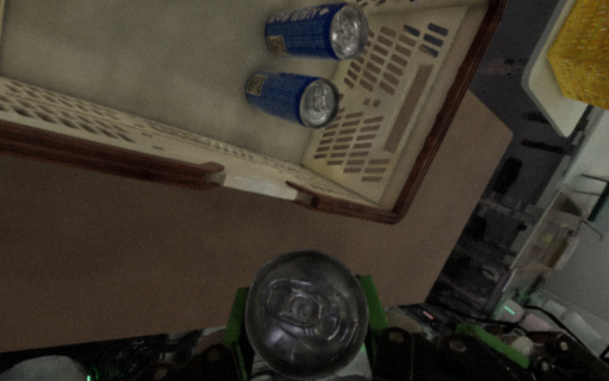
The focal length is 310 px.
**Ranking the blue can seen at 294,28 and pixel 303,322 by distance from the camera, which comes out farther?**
blue can seen at 294,28

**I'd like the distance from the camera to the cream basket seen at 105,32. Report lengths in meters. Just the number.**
0.308

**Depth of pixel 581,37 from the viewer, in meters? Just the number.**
0.793

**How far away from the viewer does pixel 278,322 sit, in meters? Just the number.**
0.119

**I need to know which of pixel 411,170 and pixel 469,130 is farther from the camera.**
pixel 469,130

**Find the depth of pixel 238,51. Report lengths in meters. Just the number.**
0.388

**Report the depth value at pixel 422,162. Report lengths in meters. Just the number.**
0.340

